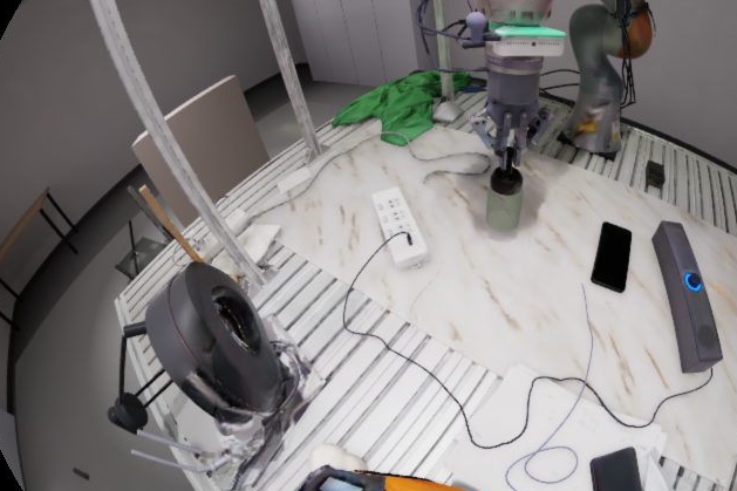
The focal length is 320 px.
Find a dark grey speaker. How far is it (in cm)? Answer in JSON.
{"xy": [677, 247], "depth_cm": 48.6}
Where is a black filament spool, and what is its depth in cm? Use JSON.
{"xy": [216, 394], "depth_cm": 30.7}
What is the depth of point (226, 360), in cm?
32.7
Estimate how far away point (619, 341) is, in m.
0.453
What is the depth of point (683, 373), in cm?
38.4
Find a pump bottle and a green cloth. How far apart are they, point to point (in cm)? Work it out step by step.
Pump bottle: pixel (499, 212), depth ≈ 55.7 cm
Green cloth: pixel (407, 100), depth ≈ 103.8 cm
Gap across the image ≈ 48.2 cm
Depth gap = 103.8 − 55.7 = 48.1 cm
Distance = √(gap across the image² + depth gap²) = √(48.2² + 48.1²) = 68.1 cm
